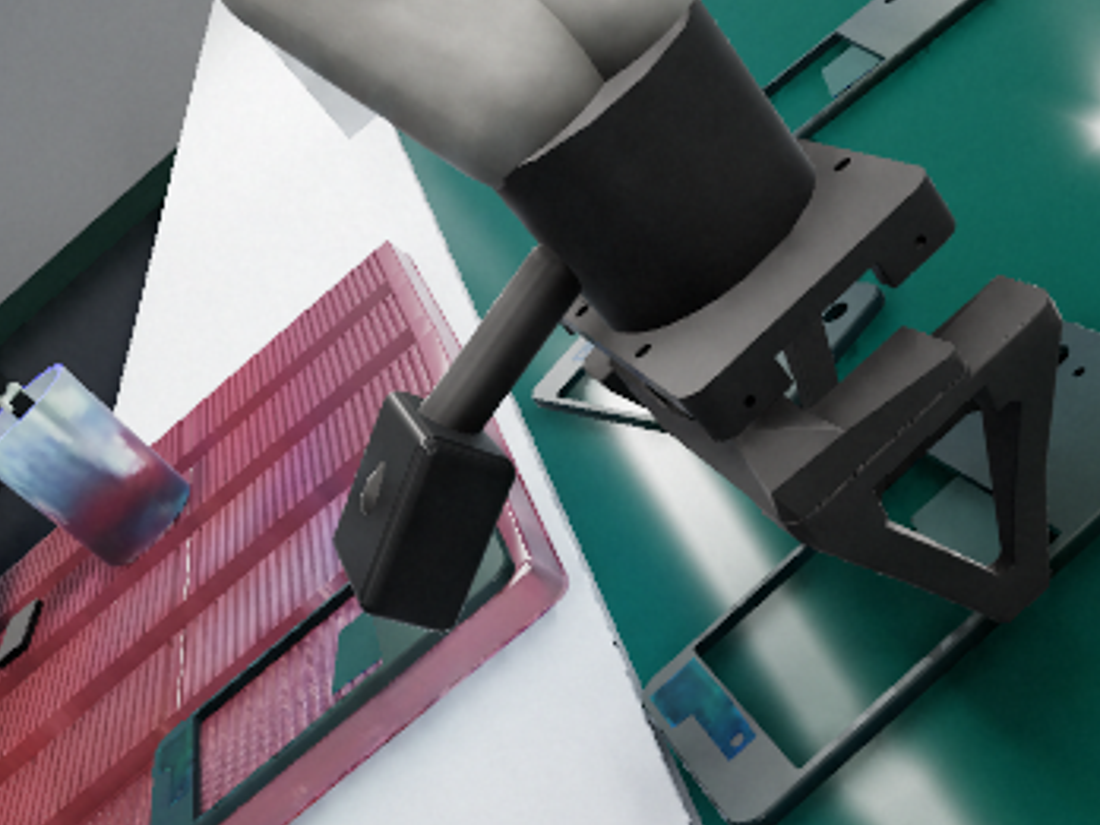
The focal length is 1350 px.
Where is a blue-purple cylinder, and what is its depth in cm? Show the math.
Position in the image: (124, 475)
Endpoints: (44, 514), (126, 425)
Apparent size = √((126 - 44)² + (514 - 425)²) = 121 px
Real size ≈ 6.1 cm
Distance from the camera = focal length × real size / apparent size = 1350 × 6.1 / 121 = 68.1 cm
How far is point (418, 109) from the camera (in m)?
0.264
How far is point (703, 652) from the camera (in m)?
0.385
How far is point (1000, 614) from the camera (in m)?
0.308
